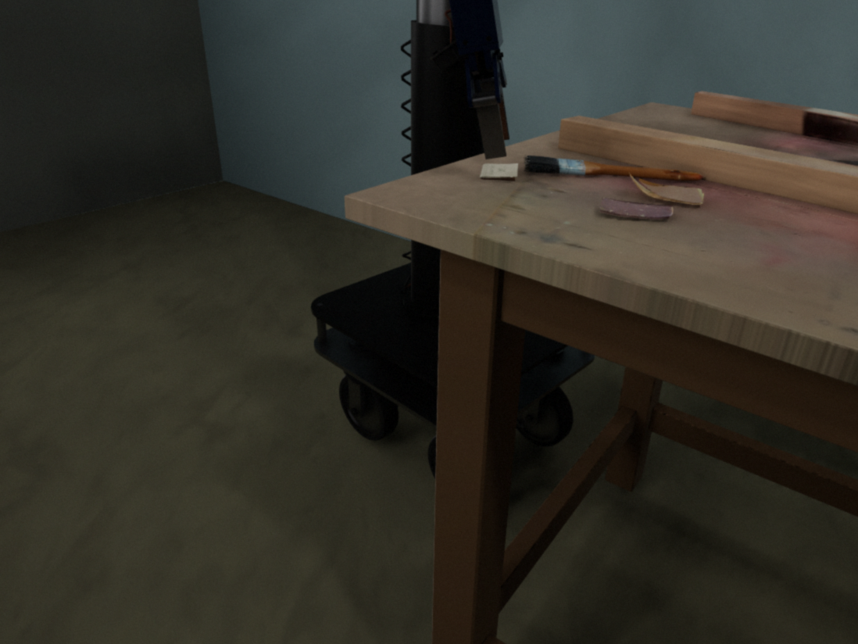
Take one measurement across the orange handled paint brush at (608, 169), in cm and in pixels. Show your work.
True span ≈ 21.0 cm
Opposite edges: (522, 163), (703, 177)
Apparent span = √((703 − 522)² + (177 − 163)²) = 182 px
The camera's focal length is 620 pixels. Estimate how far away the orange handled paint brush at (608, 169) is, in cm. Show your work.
Depth = focal length × true span ÷ apparent span = 620 × 21.0 ÷ 182 = 71.5 cm
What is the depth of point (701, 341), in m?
0.510
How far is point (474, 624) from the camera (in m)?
0.821
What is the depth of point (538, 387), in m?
1.326
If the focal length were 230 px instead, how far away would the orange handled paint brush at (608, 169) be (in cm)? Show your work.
Depth = focal length × true span ÷ apparent span = 230 × 21.0 ÷ 182 = 26.5 cm
